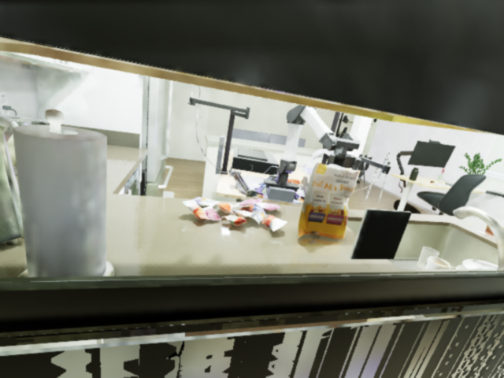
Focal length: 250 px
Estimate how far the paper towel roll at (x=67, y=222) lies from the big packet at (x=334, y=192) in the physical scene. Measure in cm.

74.6

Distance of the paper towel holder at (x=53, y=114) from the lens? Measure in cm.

41.2

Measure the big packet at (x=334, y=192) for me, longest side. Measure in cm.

26.4

